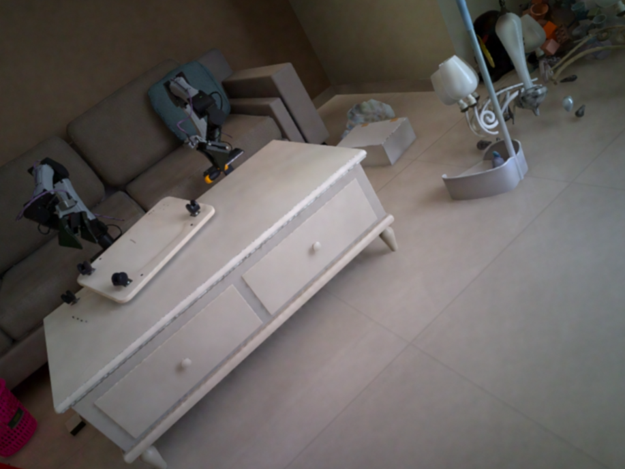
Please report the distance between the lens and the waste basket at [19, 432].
2.03 meters.
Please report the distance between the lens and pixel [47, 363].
2.58 meters.
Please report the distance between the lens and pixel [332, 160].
1.67 meters.
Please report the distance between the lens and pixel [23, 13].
2.71 meters.
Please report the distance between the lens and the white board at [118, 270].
1.69 meters.
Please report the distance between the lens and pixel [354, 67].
3.35 meters.
